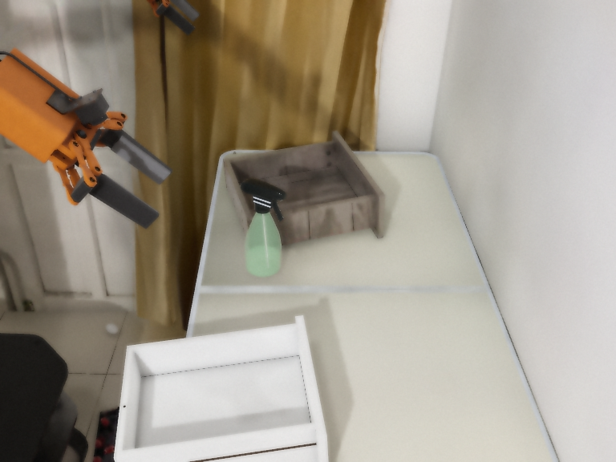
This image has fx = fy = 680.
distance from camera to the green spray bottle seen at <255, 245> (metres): 1.35
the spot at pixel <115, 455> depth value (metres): 0.93
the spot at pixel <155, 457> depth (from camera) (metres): 0.94
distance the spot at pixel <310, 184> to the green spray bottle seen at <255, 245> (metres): 0.37
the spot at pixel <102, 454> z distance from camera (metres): 1.83
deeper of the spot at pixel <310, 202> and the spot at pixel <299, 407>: spot at pixel <310, 202>
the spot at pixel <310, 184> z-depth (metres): 1.66
